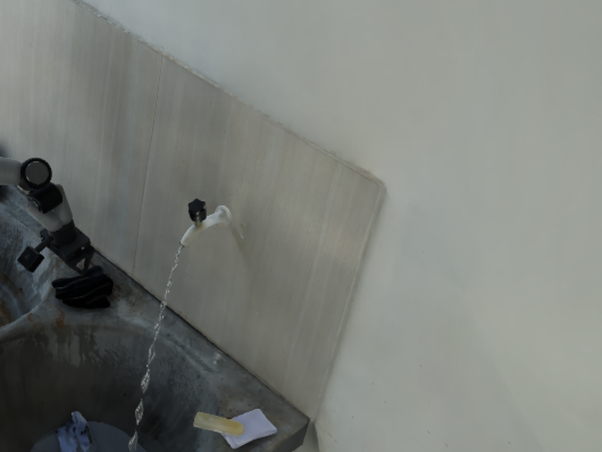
If I'm looking through this camera, how far away is the white wall tap at pixel (219, 214) (feet)? Number only.
5.8
what's the real distance the pale lilac soap block at pixel (259, 429) to the black sock at pixel (70, 289)
Answer in feet. Number only.
1.8
What depth would a depth sensor at the camera report for the pale lilac soap block at pixel (259, 429) (feet)? Number only.
5.8
What's the spatial distance between the white wall tap at pixel (219, 214) and pixel (26, 89) (feet)? Number only.
2.2
